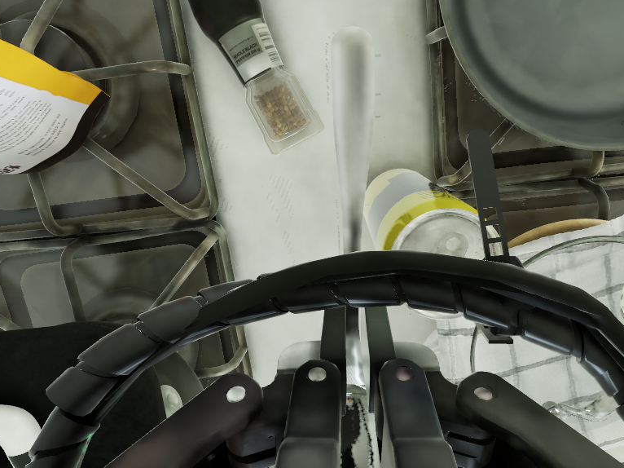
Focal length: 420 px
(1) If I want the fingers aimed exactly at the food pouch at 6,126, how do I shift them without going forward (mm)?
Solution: Left 173 millimeters / up 41 millimeters
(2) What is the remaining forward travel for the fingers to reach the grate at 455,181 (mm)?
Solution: 160 millimeters
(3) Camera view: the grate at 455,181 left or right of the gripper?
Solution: Right
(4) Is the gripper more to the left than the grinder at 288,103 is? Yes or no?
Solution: No
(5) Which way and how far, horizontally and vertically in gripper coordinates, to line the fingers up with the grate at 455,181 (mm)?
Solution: Right 77 millimeters / down 14 millimeters
